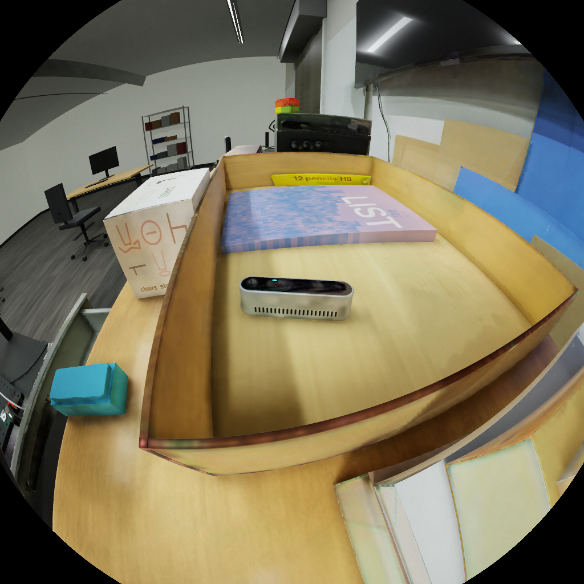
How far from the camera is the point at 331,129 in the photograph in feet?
1.533

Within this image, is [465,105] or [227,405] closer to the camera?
[227,405]

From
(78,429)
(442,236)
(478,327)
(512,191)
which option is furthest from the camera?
(512,191)

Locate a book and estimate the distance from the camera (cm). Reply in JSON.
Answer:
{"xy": [373, 223], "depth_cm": 28.8}

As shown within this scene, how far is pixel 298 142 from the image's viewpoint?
486 millimetres

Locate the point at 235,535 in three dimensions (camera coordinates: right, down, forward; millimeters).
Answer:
(-29, 125, 70)

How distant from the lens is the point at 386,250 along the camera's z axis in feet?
0.886

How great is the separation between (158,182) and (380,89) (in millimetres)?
1387

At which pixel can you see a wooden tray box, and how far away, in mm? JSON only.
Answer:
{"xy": [411, 325], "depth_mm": 179}

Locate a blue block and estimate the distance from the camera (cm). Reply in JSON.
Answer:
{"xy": [96, 399], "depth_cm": 10.1}

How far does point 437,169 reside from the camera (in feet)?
2.156

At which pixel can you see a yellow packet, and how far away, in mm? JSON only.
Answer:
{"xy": [320, 179], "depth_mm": 476}

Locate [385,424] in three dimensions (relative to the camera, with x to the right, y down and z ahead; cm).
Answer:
(3.4, 4.9, 7.1)

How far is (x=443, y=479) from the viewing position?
5.1cm

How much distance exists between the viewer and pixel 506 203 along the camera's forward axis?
393 mm

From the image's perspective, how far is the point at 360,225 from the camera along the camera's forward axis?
11.15 inches

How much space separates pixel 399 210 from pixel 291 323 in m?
0.277

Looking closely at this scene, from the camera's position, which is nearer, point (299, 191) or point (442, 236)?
point (442, 236)

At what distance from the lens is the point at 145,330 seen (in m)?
0.173

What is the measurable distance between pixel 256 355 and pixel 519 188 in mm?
721

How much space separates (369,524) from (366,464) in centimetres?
4.2
